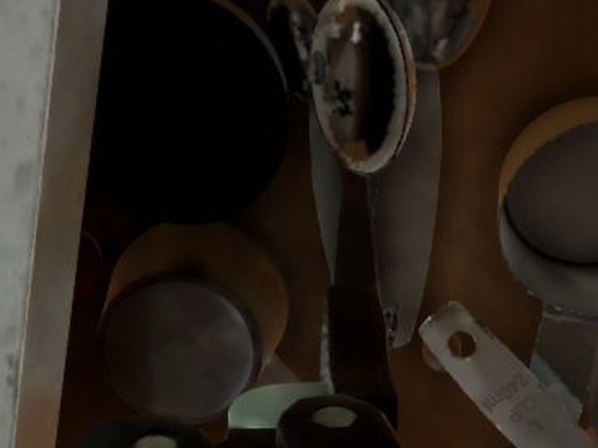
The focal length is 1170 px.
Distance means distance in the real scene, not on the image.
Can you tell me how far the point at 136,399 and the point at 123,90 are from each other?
87 millimetres

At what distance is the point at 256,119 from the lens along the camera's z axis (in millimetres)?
328

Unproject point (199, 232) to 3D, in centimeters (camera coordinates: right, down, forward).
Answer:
(-2.8, 0.2, 33.6)

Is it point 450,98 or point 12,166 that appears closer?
point 12,166

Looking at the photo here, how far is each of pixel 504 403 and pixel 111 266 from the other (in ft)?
0.405

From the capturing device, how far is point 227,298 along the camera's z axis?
31.4 cm

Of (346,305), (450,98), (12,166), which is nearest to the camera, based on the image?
(346,305)

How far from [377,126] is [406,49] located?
32mm

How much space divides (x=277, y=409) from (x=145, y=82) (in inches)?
8.15

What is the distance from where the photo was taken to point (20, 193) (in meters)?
0.178

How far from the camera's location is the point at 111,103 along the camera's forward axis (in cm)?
33.1

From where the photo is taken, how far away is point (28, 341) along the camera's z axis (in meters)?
0.190

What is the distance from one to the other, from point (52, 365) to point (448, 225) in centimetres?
15.6

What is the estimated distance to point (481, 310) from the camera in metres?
0.349

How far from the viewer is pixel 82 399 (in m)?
0.368

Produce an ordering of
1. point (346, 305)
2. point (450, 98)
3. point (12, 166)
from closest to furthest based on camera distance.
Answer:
point (346, 305)
point (12, 166)
point (450, 98)

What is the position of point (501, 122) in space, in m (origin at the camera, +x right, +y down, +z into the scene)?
(0.057, -0.028, 0.329)

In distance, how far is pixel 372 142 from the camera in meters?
0.321

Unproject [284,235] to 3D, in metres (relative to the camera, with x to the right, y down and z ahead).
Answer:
(-0.004, 0.003, 0.345)

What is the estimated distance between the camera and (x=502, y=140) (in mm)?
331

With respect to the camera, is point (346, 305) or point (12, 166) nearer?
point (346, 305)

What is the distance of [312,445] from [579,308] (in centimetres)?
21.4
